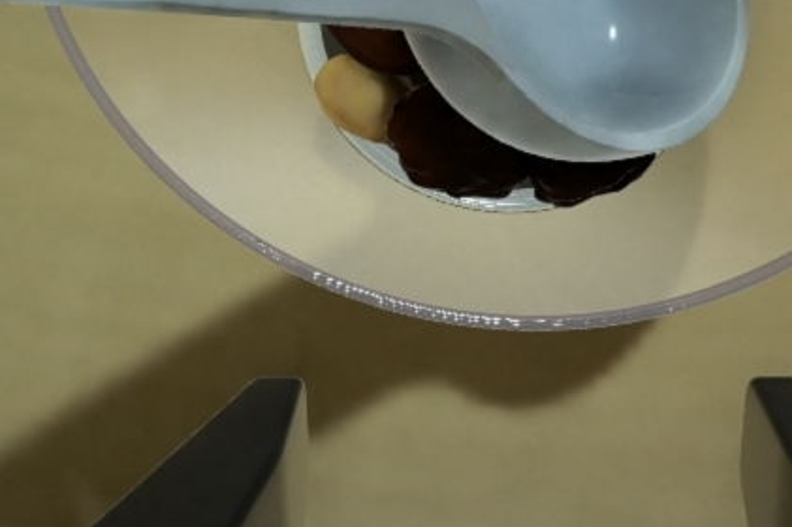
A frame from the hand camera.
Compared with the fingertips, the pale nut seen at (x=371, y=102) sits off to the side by 17 mm to the left.
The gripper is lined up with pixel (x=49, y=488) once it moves 57 mm to the left and 39 mm down.
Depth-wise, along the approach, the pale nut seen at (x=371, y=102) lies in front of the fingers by 60 mm.
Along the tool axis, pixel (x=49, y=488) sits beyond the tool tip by 43 mm.
